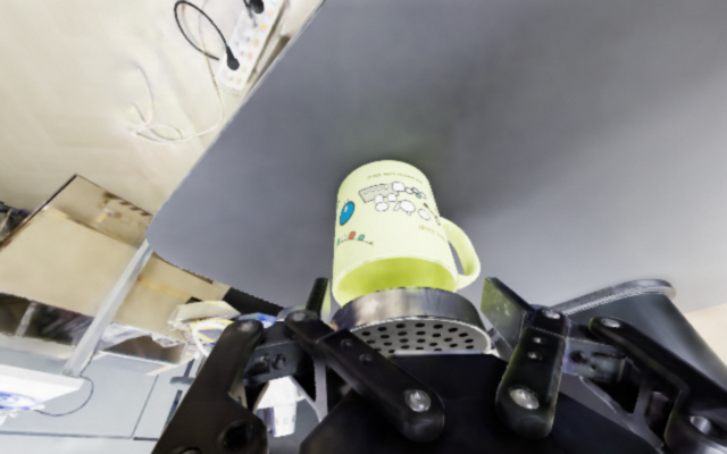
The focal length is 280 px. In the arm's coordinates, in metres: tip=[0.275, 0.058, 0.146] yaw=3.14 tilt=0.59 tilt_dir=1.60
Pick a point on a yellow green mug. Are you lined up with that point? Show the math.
Yellow green mug: pixel (399, 219)
Going straight down, the gripper lands at: (387, 184)
Error right in the image ≈ 0.001 m
Error up in the image ≈ 0.019 m (measured parallel to the ground, though from here the point appears below the landing spot)
Image right, in the arm's axes = (cos(yaw), sin(yaw)) = (cos(3.14), sin(3.14)) = (-1.000, 0.002)
Image up, in the arm's axes = (-sin(yaw), cos(yaw)) = (-0.002, -1.000)
Move = error right · image right + error up · image up = 0.001 · (-1.000, 0.002) + 0.019 · (-0.002, -1.000) = (-0.001, -0.019) m
Target = tip + move = (0.275, 0.058) + (-0.001, -0.019) = (0.274, 0.039) m
Length of the move = √((-0.001)² + (-0.019)²) = 0.019 m
Lined up (within 0.02 m)? 0.019 < 0.02, so yes
